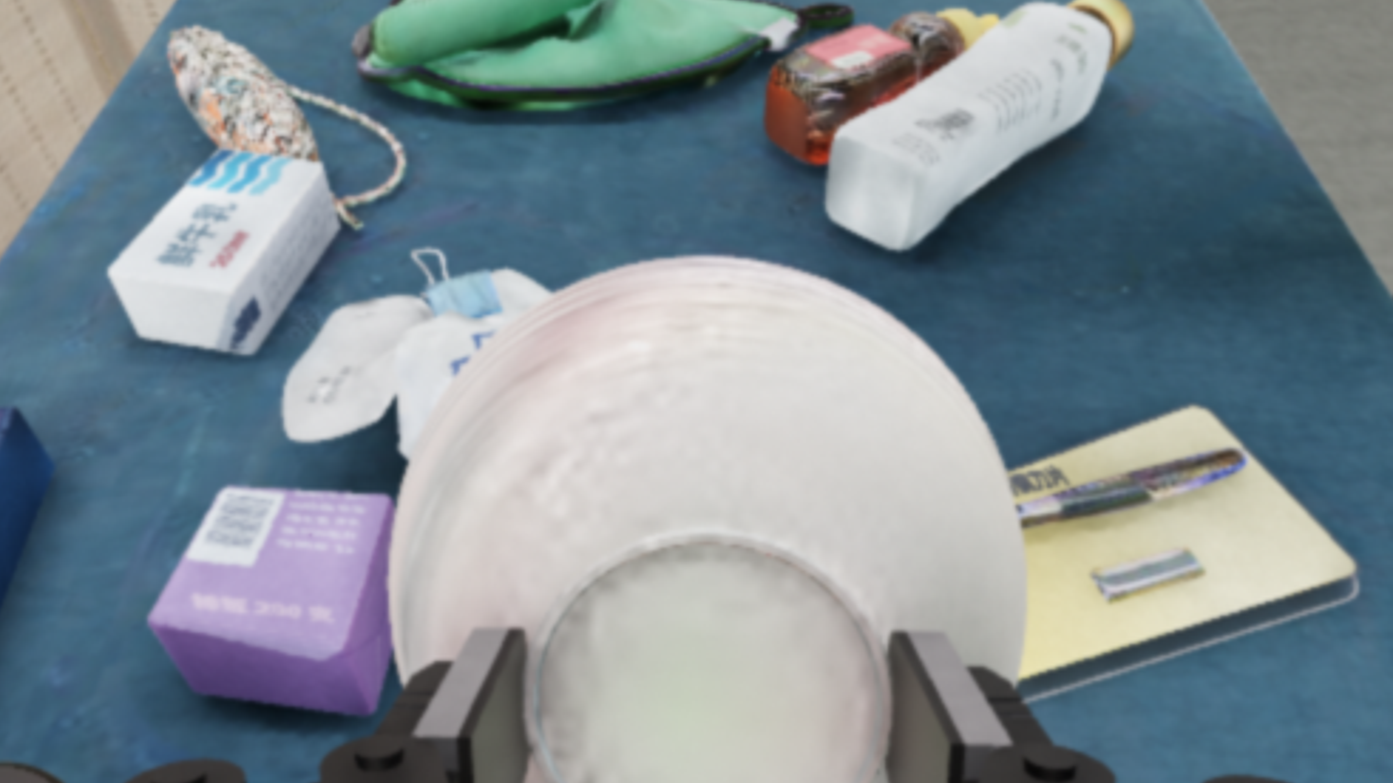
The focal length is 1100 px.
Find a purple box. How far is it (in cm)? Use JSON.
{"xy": [322, 628], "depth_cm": 36.3}
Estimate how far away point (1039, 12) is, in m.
0.595
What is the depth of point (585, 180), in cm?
61.4
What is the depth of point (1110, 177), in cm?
59.3
